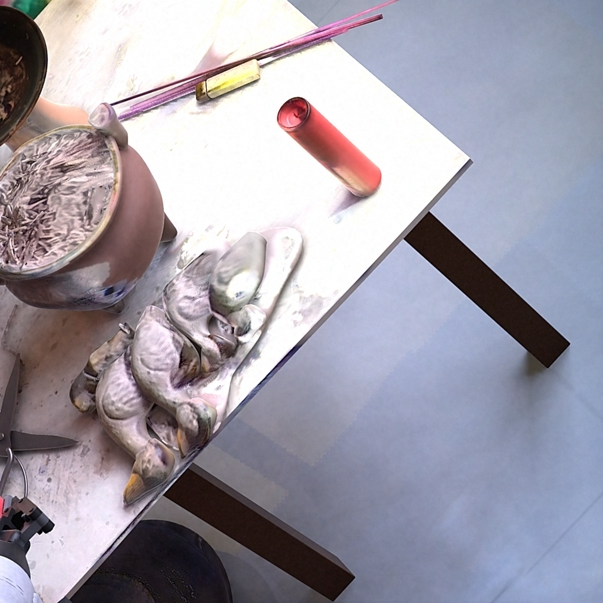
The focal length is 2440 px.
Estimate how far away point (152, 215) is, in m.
2.413
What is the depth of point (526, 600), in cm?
272.0
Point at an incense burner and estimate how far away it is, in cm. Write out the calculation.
Pixel: (83, 198)
Edge pixels: (29, 140), (119, 313)
Size in the image = sqrt((119 - 29)^2 + (313 - 140)^2) = 195 px
Physical size ≈ 19.9 cm
Depth = focal length * physical size / size in the image = 2440 * 19.9 / 195 = 249.0 cm
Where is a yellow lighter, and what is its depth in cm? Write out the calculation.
Pixel: (252, 69)
Edge pixels: (195, 95), (259, 67)
Size in the image = sqrt((259 - 195)^2 + (95 - 67)^2) = 70 px
Physical size ≈ 7.7 cm
Depth = focal length * physical size / size in the image = 2440 * 7.7 / 70 = 268.4 cm
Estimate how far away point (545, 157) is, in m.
2.942
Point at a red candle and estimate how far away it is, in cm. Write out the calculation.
Pixel: (318, 131)
Edge pixels: (316, 160), (342, 133)
Size in the image = sqrt((342 - 316)^2 + (160 - 133)^2) = 37 px
Physical size ≈ 3.6 cm
Depth = focal length * physical size / size in the image = 2440 * 3.6 / 37 = 237.4 cm
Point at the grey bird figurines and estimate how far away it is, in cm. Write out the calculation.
Pixel: (212, 291)
Edge pixels: (108, 434), (300, 254)
Size in the image = sqrt((300 - 108)^2 + (434 - 254)^2) = 263 px
Physical size ≈ 26.0 cm
Depth = focal length * physical size / size in the image = 2440 * 26.0 / 263 = 241.2 cm
